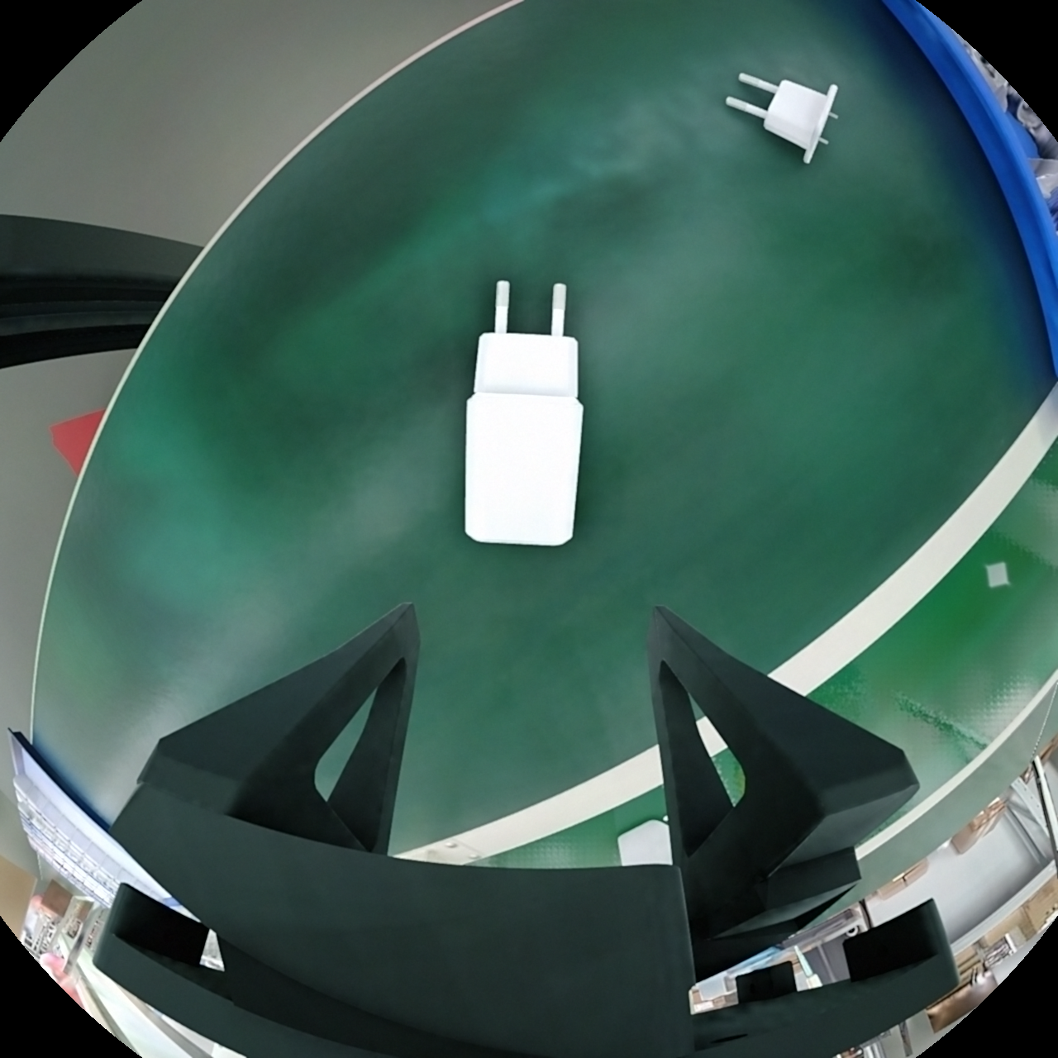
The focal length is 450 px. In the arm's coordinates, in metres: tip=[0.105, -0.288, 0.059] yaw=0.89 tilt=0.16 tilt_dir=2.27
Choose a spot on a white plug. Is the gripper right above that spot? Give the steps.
White plug: at (804, 125)
Where the gripper would land: (530, 521)
Offset right in the picture ≈ 0.109 m
Offset up in the picture ≈ 0.178 m
Picture right, in the arm's axes = (cos(yaw), sin(yaw)) = (cos(0.89), sin(0.89)) = (0.629, 0.777)
Picture up, in the arm's axes = (-sin(yaw), cos(yaw)) = (-0.777, 0.629)
Move = offset right × picture right + offset up × picture up = 0.109 × (0.629, 0.777) + 0.178 × (-0.777, 0.629) = (-0.070, 0.197) m
Target = tip + move = (0.105, -0.288) + (-0.070, 0.197) = (0.035, -0.091) m
Length of the move = √((-0.070)² + 0.197²) = 0.209 m
Lined up (within 0.02 m)? 0.209 ≥ 0.02, so no
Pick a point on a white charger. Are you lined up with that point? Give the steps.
White charger: at (536, 383)
Where the gripper would land: (530, 521)
Offset right in the picture ≈ 0.002 m
Offset up in the picture ≈ 0.058 m
Picture right, in the arm's axes = (cos(yaw), sin(yaw)) = (cos(0.89), sin(0.89)) = (0.629, 0.777)
Picture up, in the arm's axes = (-sin(yaw), cos(yaw)) = (-0.777, 0.629)
Move = offset right × picture right + offset up × picture up = 0.002 × (0.629, 0.777) + 0.058 × (-0.777, 0.629) = (-0.044, 0.038) m
Target = tip + move = (0.105, -0.288) + (-0.044, 0.038) = (0.061, -0.250) m
Length of the move = √((-0.044)² + 0.038²) = 0.058 m
Lined up (within 0.02 m)? 0.058 ≥ 0.02, so no
